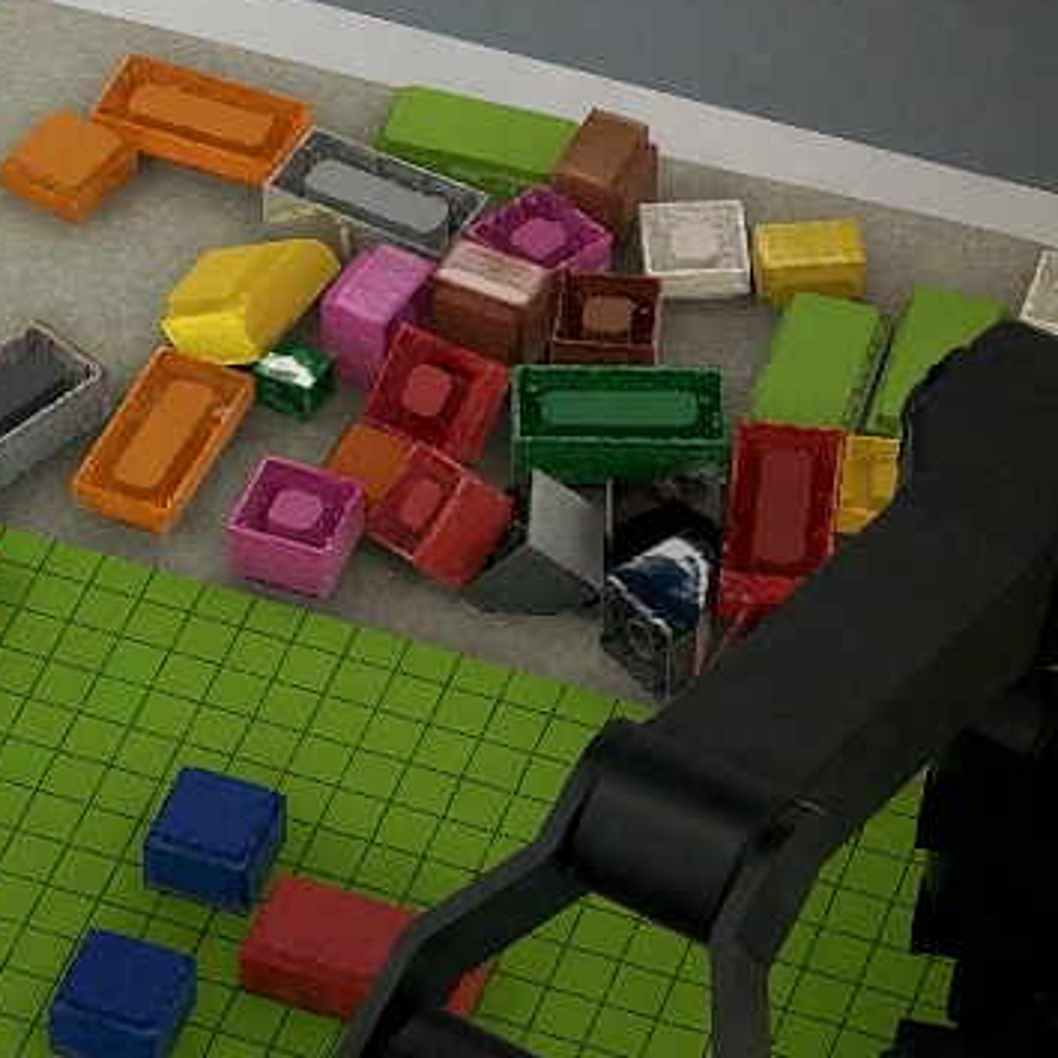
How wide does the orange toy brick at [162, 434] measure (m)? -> Probably around 0.03 m.
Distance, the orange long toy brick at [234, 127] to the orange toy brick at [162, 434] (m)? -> Close to 0.14 m.
